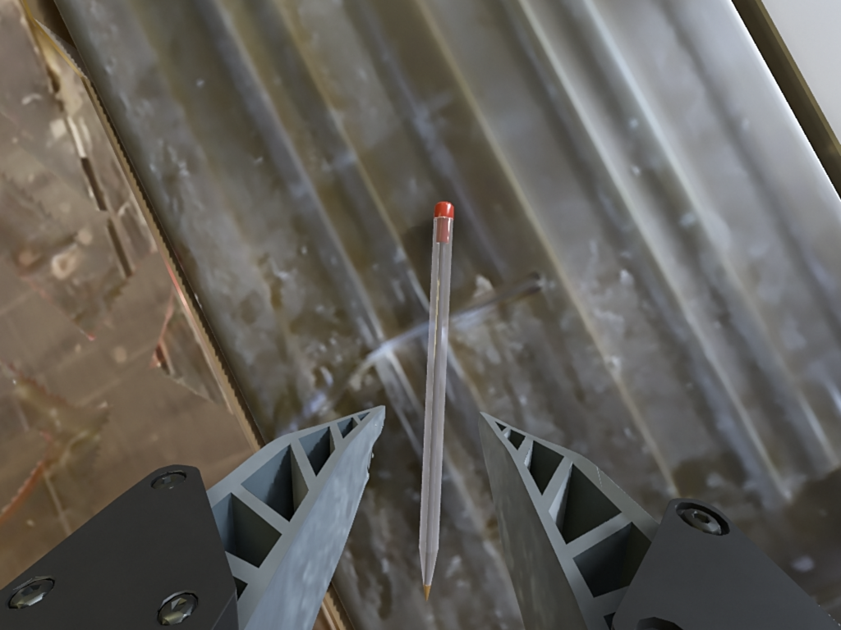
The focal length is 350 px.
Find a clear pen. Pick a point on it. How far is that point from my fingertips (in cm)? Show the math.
Where the fingertips would meet: pixel (431, 415), depth ≈ 11.3 cm
Clear pen: pixel (429, 510), depth ≈ 12.1 cm
Ahead = object depth - fingertip depth = 12.1 - 11.3 = 0.8 cm
Right of the fingertips ≈ 0.0 cm
Down from the fingertips ≈ 3.6 cm
Distance = √(ahead² + right² + down²) = √(0.8² + 0.0² + 3.6²) = 3.7 cm
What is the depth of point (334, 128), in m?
0.133
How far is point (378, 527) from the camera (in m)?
0.131
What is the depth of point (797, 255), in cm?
12.3
